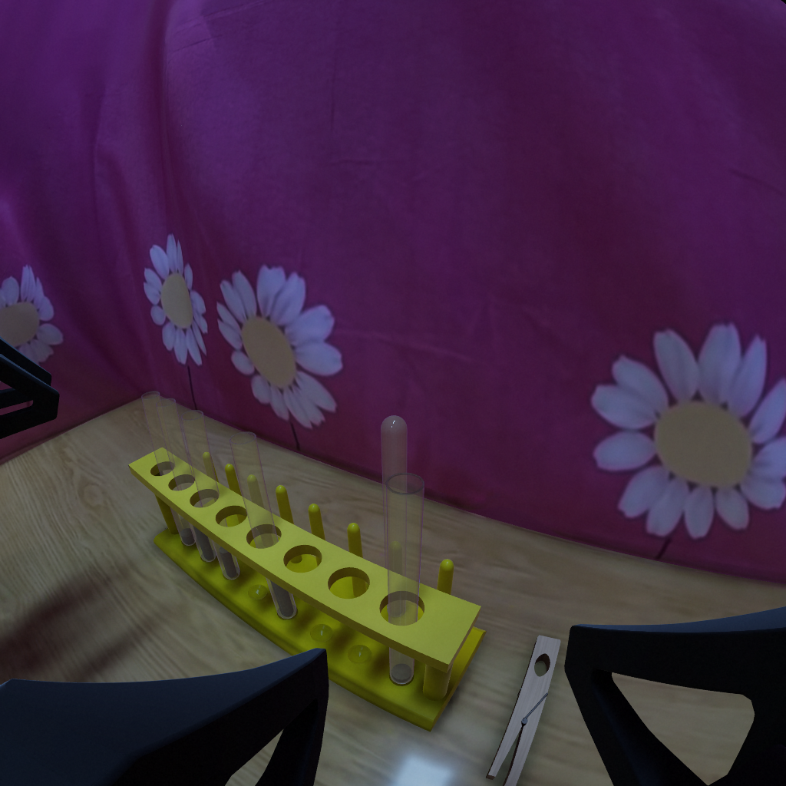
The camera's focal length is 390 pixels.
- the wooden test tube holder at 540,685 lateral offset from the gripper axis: right by 7.8 centimeters
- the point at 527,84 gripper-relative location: right by 7.9 centimeters, then up by 29.4 centimeters, then forward by 8.9 centimeters
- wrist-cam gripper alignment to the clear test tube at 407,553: left by 0.8 centimeters, then up by 0.9 centimeters
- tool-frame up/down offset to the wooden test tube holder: down by 10.2 centimeters
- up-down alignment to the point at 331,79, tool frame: up by 36.9 centimeters
